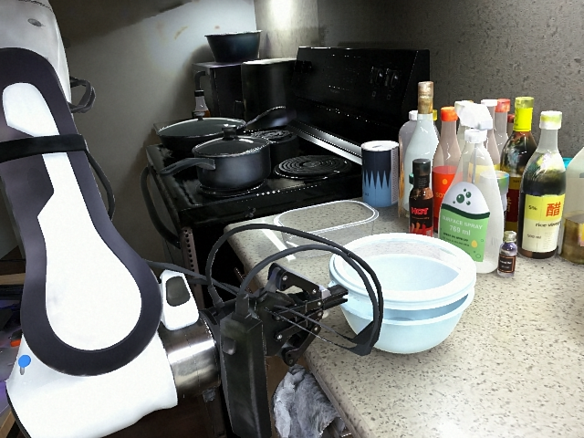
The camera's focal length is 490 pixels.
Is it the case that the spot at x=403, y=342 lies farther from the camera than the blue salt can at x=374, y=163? No
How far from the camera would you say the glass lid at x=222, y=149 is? 1153 millimetres
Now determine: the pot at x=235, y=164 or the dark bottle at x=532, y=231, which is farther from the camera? The pot
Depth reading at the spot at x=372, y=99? 1310 millimetres
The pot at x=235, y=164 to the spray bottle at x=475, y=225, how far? 572 millimetres
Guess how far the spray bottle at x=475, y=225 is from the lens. 792 millimetres
